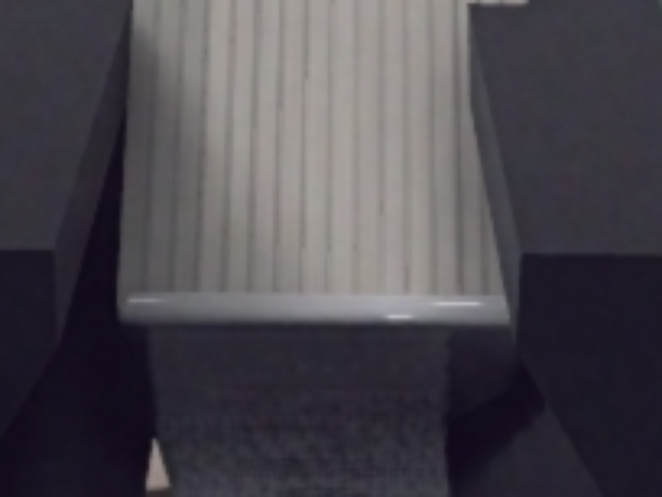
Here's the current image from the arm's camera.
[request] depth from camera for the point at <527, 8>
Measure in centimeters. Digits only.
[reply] 7.4
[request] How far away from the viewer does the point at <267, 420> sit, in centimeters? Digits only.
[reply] 8.1
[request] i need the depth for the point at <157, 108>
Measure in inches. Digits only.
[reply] 2.8
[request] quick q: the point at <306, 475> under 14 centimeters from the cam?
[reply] yes
